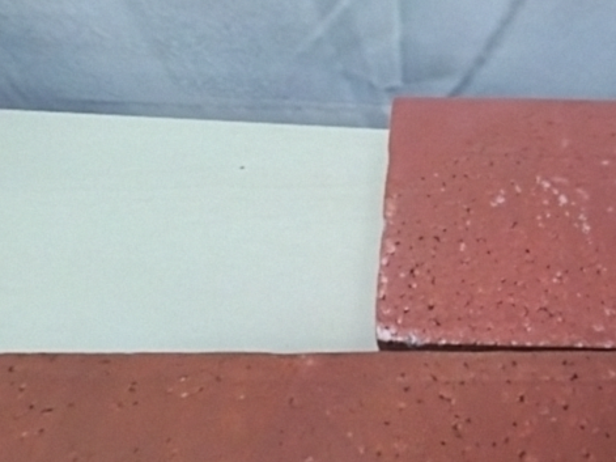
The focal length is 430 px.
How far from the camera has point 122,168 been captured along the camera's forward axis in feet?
0.917

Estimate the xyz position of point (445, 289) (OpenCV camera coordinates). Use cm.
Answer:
(4.7, 2.0, 13.3)

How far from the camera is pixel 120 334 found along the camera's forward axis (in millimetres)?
213

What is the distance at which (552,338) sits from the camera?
114 millimetres

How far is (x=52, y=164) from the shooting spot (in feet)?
0.959

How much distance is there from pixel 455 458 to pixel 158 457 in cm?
7.9

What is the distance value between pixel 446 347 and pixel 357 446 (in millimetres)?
39

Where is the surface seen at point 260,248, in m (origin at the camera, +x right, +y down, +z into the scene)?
(-0.018, 0.010, 0.224)

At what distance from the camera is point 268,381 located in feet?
0.423

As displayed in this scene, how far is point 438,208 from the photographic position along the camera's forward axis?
0.500 feet

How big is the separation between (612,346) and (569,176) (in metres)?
0.070

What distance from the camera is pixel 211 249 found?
23.1cm

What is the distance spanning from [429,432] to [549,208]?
0.300ft

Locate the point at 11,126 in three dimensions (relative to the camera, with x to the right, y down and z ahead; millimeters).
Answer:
(-166, -59, 321)

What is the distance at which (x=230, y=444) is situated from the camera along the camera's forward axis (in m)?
0.121

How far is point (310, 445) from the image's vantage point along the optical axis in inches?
4.53

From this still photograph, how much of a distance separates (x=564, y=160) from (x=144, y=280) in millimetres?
197
